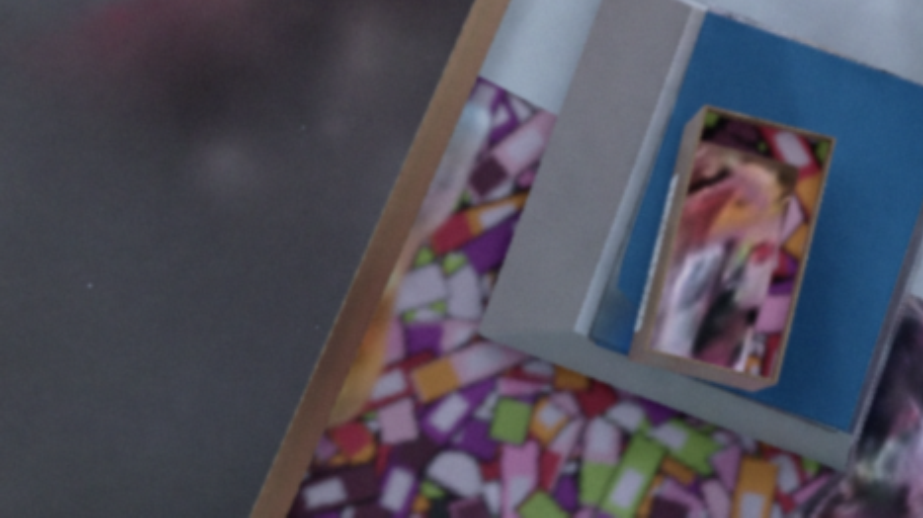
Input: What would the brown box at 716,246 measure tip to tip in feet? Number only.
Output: 0.7
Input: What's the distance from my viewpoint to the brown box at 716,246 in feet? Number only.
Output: 12.0
